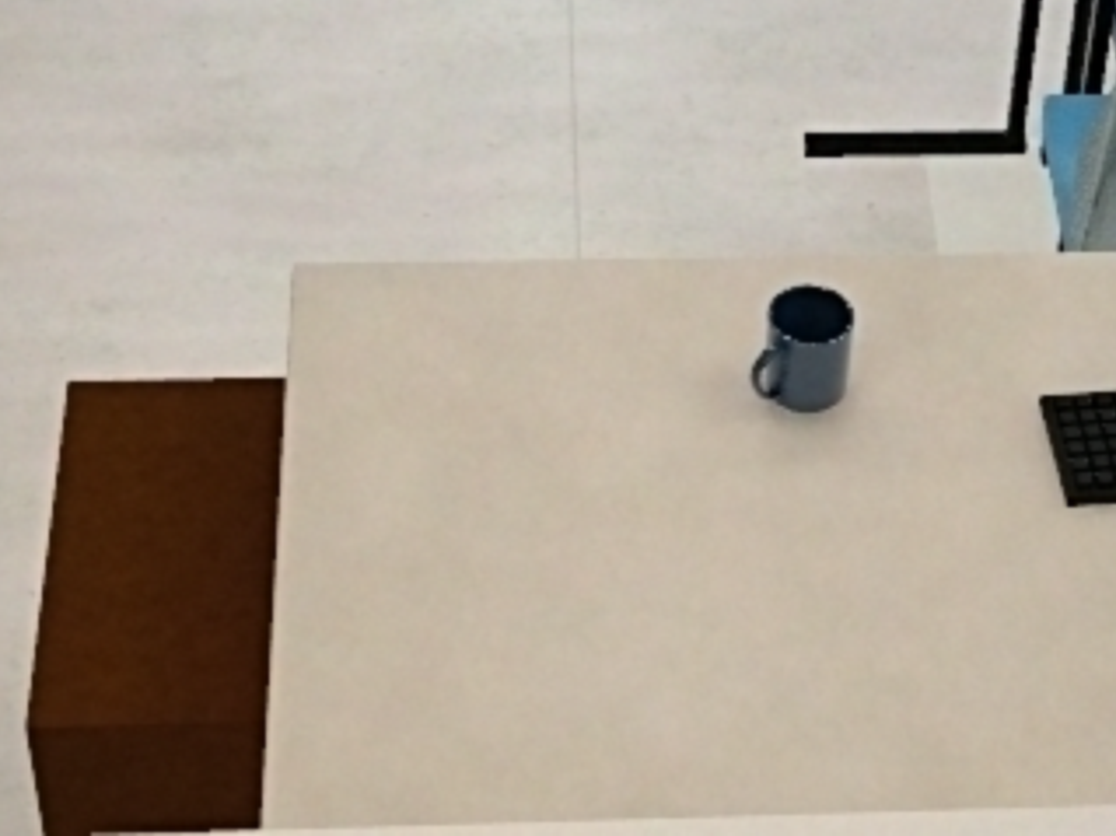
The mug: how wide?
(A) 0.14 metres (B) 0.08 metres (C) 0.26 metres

B

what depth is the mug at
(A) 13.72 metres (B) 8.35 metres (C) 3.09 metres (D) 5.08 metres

C

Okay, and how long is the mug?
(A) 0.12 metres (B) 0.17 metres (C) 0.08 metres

A

